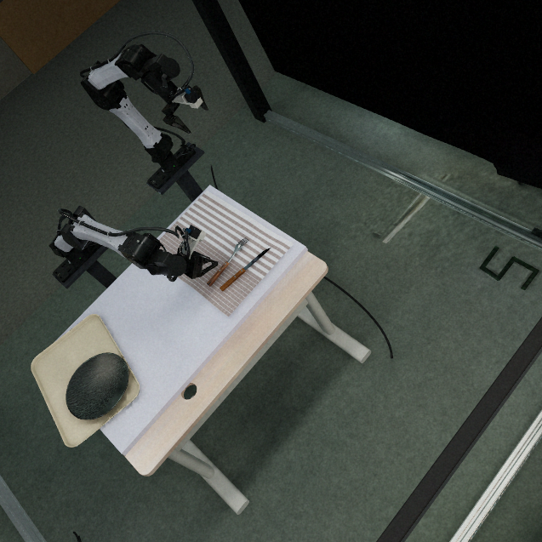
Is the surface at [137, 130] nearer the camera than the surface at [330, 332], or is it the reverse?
the surface at [137, 130]
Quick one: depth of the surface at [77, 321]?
approx. 209 centimetres
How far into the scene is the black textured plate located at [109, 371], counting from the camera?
approx. 192 centimetres
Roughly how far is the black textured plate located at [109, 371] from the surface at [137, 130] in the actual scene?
approx. 80 centimetres
